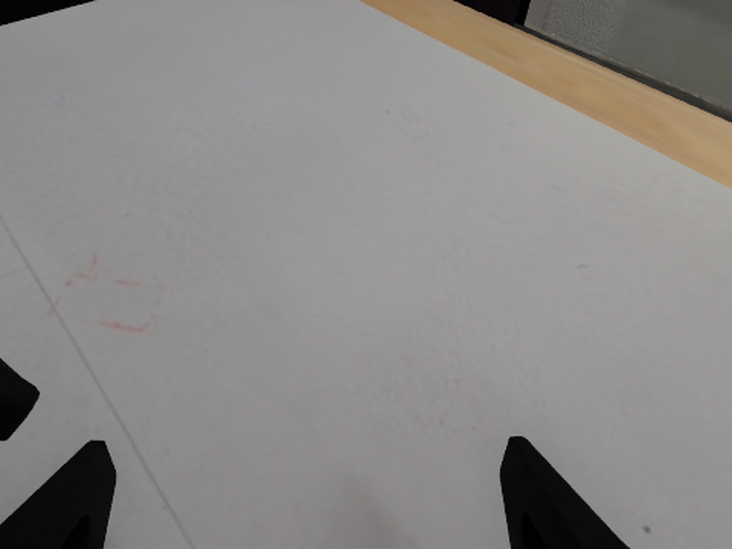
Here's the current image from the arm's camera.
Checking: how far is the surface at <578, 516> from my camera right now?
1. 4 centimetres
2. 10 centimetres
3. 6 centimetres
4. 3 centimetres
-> 2
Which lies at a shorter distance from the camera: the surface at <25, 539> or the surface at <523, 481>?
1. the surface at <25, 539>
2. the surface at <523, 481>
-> 1
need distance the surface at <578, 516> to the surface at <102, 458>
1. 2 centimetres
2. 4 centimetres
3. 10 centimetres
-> 3
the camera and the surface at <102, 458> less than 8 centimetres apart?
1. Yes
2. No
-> 2
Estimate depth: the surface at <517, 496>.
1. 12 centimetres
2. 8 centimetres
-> 1
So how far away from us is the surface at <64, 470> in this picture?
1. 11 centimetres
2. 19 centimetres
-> 1
